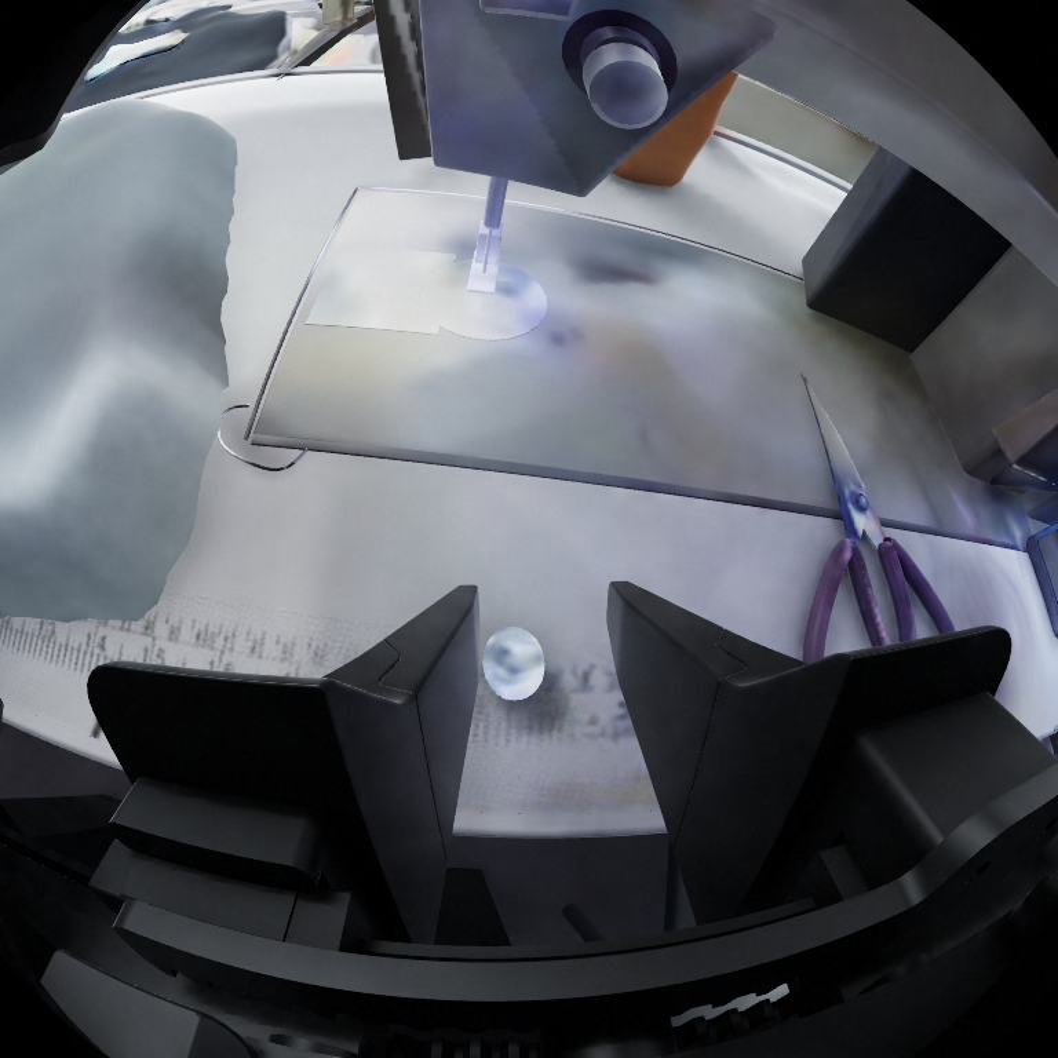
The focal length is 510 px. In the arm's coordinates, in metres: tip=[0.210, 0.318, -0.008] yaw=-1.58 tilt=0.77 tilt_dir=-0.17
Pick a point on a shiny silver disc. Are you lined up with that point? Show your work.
Shiny silver disc: pixel (507, 661)
Going straight down, the gripper lands at: (518, 637)
Error right in the picture ≈ -0.004 m
Error up in the picture ≈ -0.007 m
Picture right, in the arm's axes = (cos(yaw), sin(yaw)) = (cos(-1.58), sin(-1.58)) = (-0.009, -1.000)
Picture up, in the arm's axes = (-sin(yaw), cos(yaw)) = (1.000, -0.009)
Move = error right * picture right + error up * picture up = -0.004 * (-0.009, -1.000) + (-0.007) * (1.000, -0.009) = (-0.007, 0.004) m
Target = tip + move = (0.210, 0.318) + (-0.007, 0.004) = (0.203, 0.322) m
Distance to move = sqrt((-0.007)^2 + 0.004^2) = 0.008 m
Lined up (within 0.02 m)? 0.008 < 0.02, so yes
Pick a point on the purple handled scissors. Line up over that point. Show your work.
Purple handled scissors: pixel (901, 566)
Going straight down, the gripper lands at: (518, 637)
Error right in the picture ≈ 0.171 m
Error up in the picture ≈ 0.023 m
Picture right, in the arm's axes = (cos(yaw), sin(yaw)) = (cos(-1.58), sin(-1.58)) = (-0.009, -1.000)
Picture up, in the arm's axes = (-sin(yaw), cos(yaw)) = (1.000, -0.009)
Move = error right * picture right + error up * picture up = 0.171 * (-0.009, -1.000) + 0.023 * (1.000, -0.009) = (0.021, -0.171) m
Target = tip + move = (0.210, 0.318) + (0.021, -0.171) = (0.231, 0.147) m
Distance to move = sqrt(0.021^2 + (-0.171)^2) = 0.172 m
Already lined up (within 0.02 m)? 0.172 >= 0.02, so no
